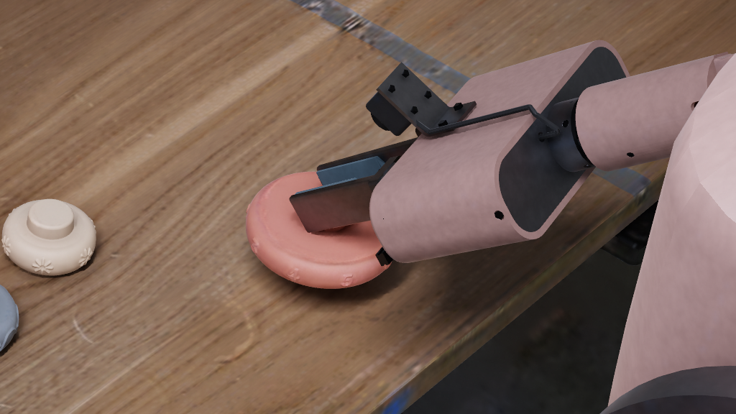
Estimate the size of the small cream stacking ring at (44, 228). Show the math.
True size ≈ 5.0 cm
Edge pixels: (2, 237), (96, 237)
Size in pixels = 96 - 2 = 94 px
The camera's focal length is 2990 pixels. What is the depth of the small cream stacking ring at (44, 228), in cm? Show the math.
Depth = focal length * true size / size in pixels = 2990 * 5.0 / 94 = 159.0 cm
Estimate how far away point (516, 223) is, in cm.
146.0
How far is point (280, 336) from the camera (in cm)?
159.6
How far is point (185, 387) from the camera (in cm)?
155.7
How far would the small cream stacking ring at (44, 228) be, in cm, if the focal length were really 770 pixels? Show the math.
Depth = focal length * true size / size in pixels = 770 * 5.0 / 94 = 41.0 cm
